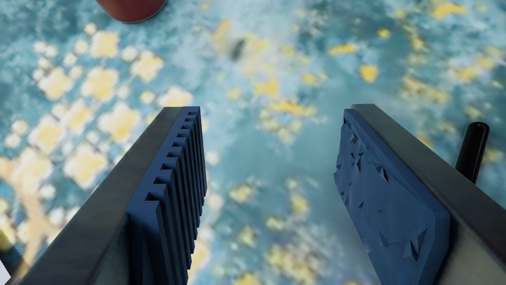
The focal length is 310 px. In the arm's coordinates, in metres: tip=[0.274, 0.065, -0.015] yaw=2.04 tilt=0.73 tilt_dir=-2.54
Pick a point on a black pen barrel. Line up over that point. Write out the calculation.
Black pen barrel: pixel (472, 133)
Spot straight below the gripper: (279, 186)
Error right in the image ≈ 0.091 m
Error up in the image ≈ 0.021 m
Image right, in the arm's axes = (cos(yaw), sin(yaw)) = (cos(2.04), sin(2.04)) = (-0.452, 0.892)
Image up, in the arm's axes = (-sin(yaw), cos(yaw)) = (-0.892, -0.452)
Move = error right · image right + error up · image up = 0.091 · (-0.452, 0.892) + 0.021 · (-0.892, -0.452) = (-0.060, 0.072) m
New position = tip + move = (0.274, 0.065) + (-0.060, 0.072) = (0.214, 0.137) m
Distance to move = √((-0.060)² + 0.072²) = 0.094 m
Lined up to begin with (within 0.02 m)? 0.094 ≥ 0.02, so no
